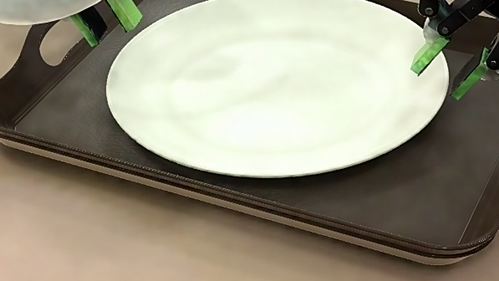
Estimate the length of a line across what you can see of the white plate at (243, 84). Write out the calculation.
Actual span: about 25.7 cm
Endpoints: (107, 84), (448, 84)
Apparent span = 448 - 107 = 341 px
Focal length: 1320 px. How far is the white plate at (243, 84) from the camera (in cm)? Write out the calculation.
Distance = focal length * actual span / apparent span = 1320 * 25.7 / 341 = 99.5 cm
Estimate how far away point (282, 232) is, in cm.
90.1
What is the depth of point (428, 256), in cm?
83.7
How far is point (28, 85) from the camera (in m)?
1.028
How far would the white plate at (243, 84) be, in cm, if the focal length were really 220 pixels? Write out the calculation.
Distance = focal length * actual span / apparent span = 220 * 25.7 / 341 = 16.6 cm
